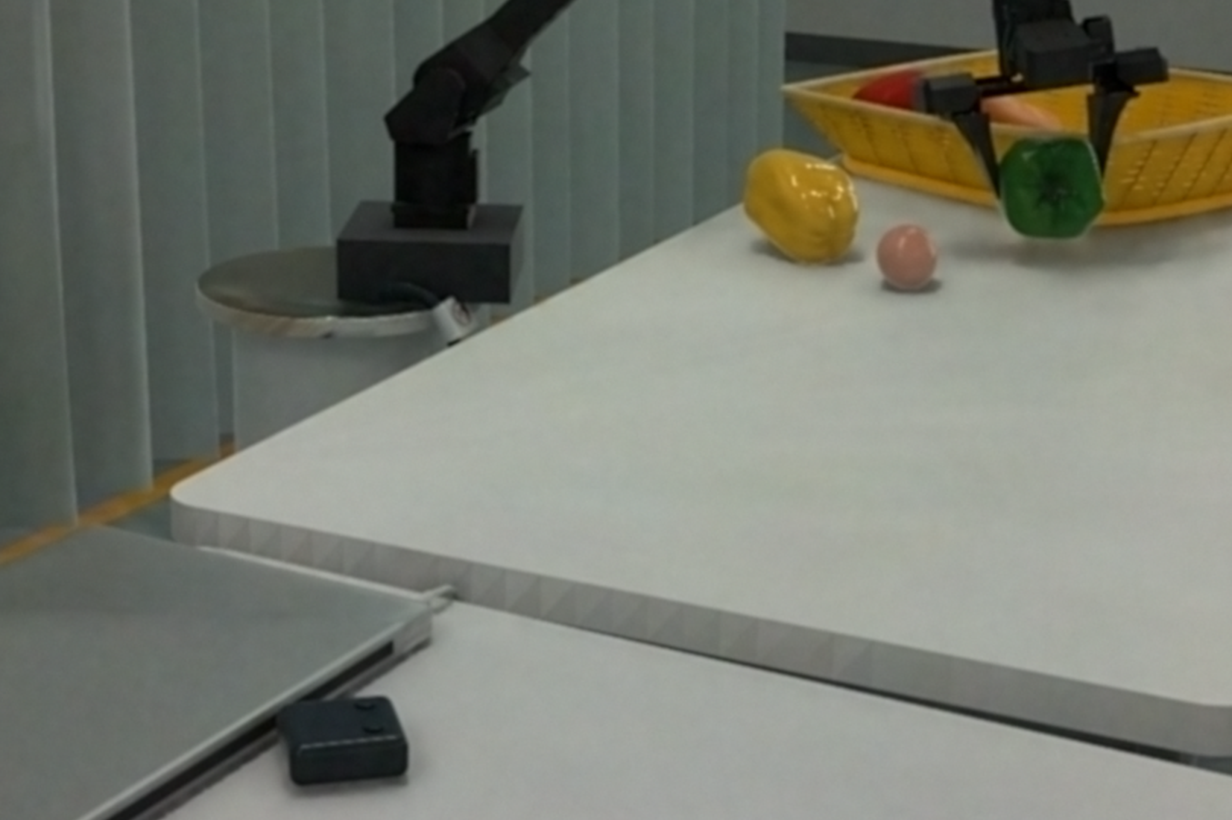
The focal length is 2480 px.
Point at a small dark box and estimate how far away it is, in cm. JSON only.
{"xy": [344, 723], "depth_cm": 107.2}
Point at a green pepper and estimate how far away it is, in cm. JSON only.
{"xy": [1059, 190], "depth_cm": 186.5}
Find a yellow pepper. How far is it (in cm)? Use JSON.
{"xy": [808, 195], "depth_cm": 186.0}
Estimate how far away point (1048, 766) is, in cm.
109.2
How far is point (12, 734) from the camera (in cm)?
106.1
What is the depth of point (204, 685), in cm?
111.3
